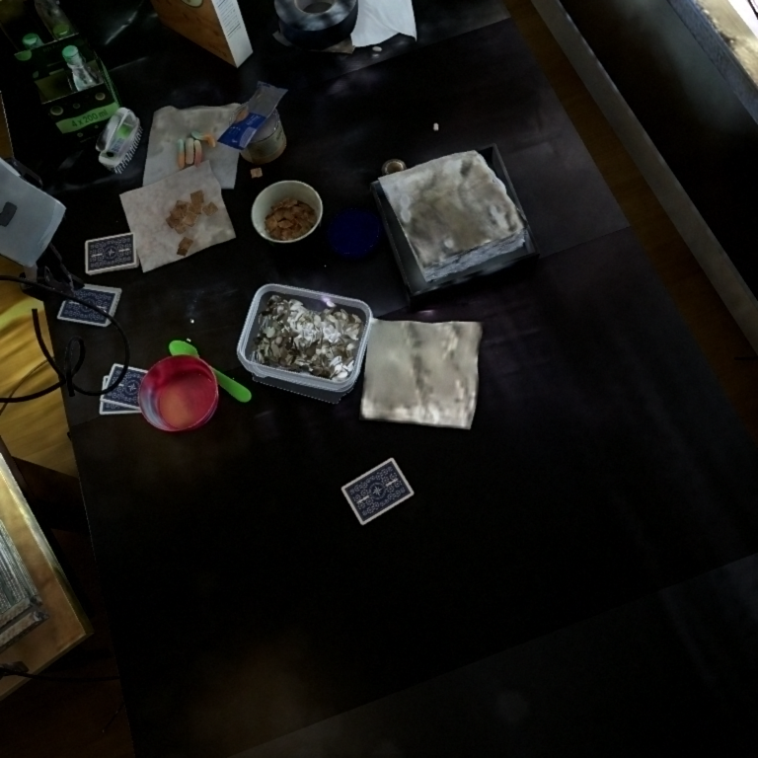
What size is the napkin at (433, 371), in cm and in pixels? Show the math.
Actual size ≈ 17.3 cm
Edges: (365, 367), (477, 375)
Apparent size = √((477 - 365)² + (375 - 367)²) = 112 px
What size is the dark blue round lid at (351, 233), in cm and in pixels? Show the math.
Actual size ≈ 9.1 cm
Edges: (327, 233), (381, 233)
Apparent size = 381 - 327 = 54 px
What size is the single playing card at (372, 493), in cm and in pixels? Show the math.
Actual size ≈ 8.8 cm
Edges: (351, 506), (403, 475)
Apparent size = √((403 - 351)² + (506 - 475)²) = 61 px
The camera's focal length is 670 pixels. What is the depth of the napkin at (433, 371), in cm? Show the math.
Distance = focal length · actual size / apparent size = 670 · 17.3 / 112 = 103.5 cm
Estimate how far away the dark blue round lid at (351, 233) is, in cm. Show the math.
Distance = focal length · actual size / apparent size = 670 · 9.1 / 54 = 112.9 cm
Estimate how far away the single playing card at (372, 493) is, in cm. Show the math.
Distance = focal length · actual size / apparent size = 670 · 8.8 / 61 = 96.7 cm
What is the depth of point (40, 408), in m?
1.854
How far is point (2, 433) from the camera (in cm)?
183.7
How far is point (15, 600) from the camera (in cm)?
93.1
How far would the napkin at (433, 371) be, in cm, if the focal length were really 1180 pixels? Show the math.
Distance = focal length · actual size / apparent size = 1180 · 17.3 / 112 = 182.3 cm
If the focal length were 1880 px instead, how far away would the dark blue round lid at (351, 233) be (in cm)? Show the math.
Distance = focal length · actual size / apparent size = 1880 · 9.1 / 54 = 316.8 cm
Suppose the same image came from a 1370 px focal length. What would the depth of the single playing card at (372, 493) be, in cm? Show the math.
Distance = focal length · actual size / apparent size = 1370 · 8.8 / 61 = 197.6 cm
